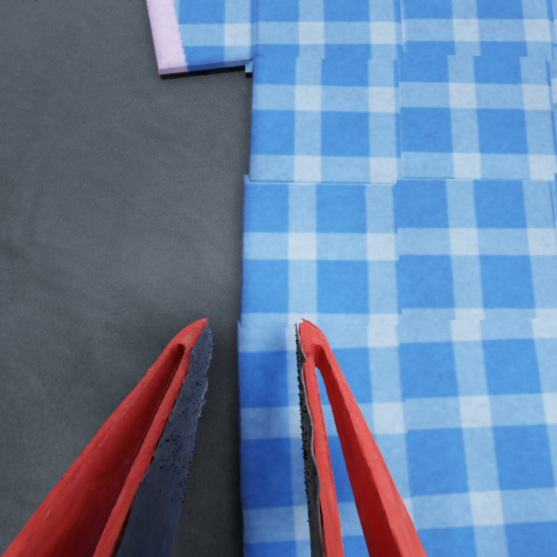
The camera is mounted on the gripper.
Operator: left/right distance from the fingertips to pixel (417,191)
Use centimetres.
Robot: Right: 7.9 cm.
Operator: how far do the fingers have to go forward to get to pixel (345,106)
Use centimetres.
Robot: 10.2 cm.
Operator: Please say whether pixel (180,228) lies to the right of the robot's hand. Answer yes or no.
Robot: No.
Operator: Is pixel (345,106) further left than the gripper is? Answer yes or no.
Robot: No.
